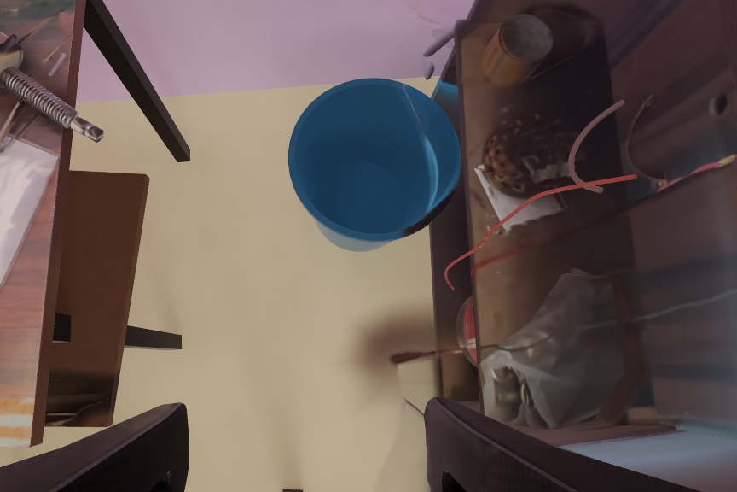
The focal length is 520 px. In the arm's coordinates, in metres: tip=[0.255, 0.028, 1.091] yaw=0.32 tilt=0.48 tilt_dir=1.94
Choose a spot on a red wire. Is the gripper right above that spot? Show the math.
Red wire: pixel (565, 188)
Where the gripper would land: (312, 364)
Offset right in the image ≈ 0.213 m
Offset up in the image ≈ 0.152 m
Image right, in the arm's axes = (cos(yaw), sin(yaw)) = (cos(0.32), sin(0.32)) = (0.949, 0.315)
Image up, in the arm's axes = (-sin(yaw), cos(yaw)) = (-0.315, 0.949)
Move = offset right × image right + offset up × image up = 0.213 × (0.949, 0.315) + 0.152 × (-0.315, 0.949) = (0.154, 0.211) m
New position = tip + move = (0.255, 0.028) + (0.154, 0.211) = (0.409, 0.239) m
Distance to move = √(0.154² + 0.211²) = 0.261 m
Lined up (within 0.02 m)? 0.261 ≥ 0.02, so no
